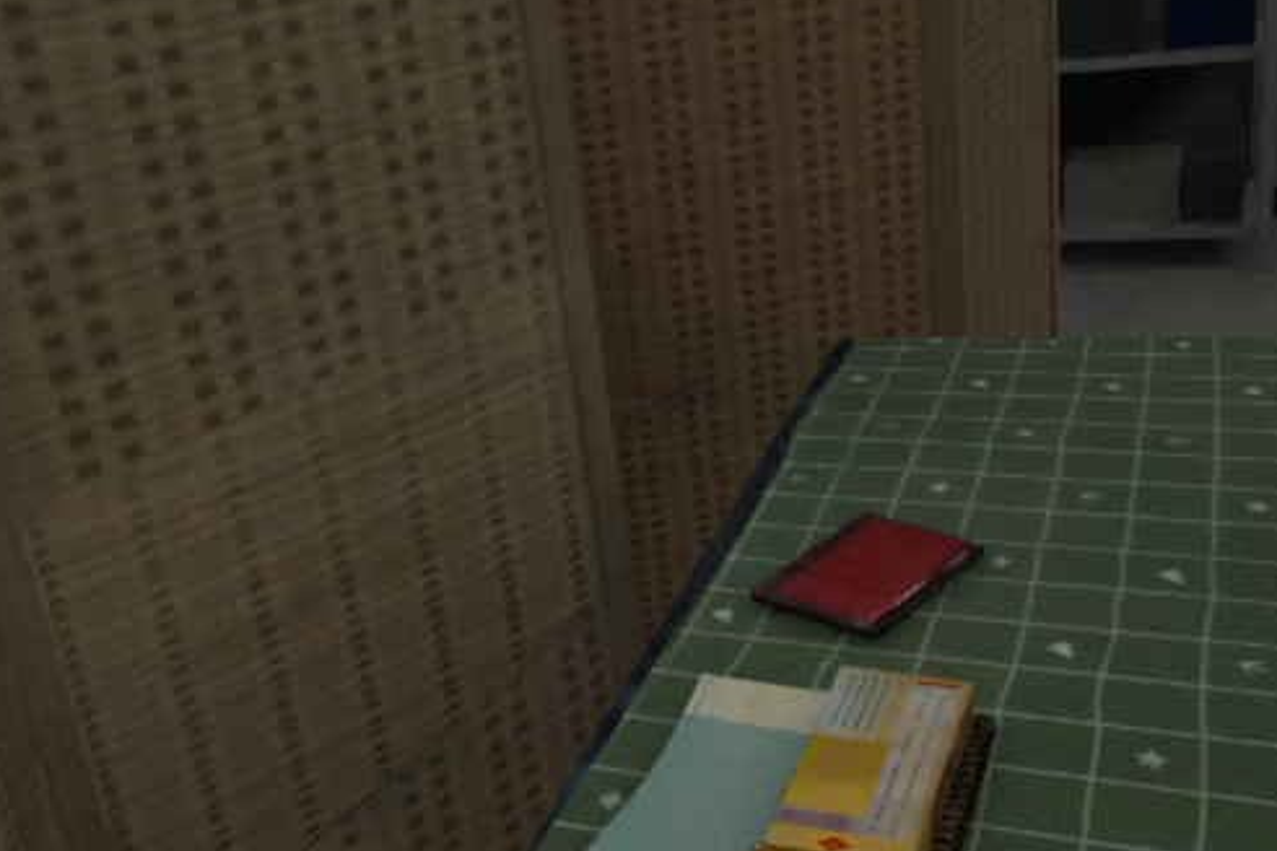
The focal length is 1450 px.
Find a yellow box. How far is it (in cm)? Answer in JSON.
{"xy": [888, 761], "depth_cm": 68.2}
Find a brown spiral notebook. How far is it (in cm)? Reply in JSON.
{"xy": [956, 800], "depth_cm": 68.6}
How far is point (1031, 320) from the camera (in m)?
1.802
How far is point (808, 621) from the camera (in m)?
0.873
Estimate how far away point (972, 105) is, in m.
1.481
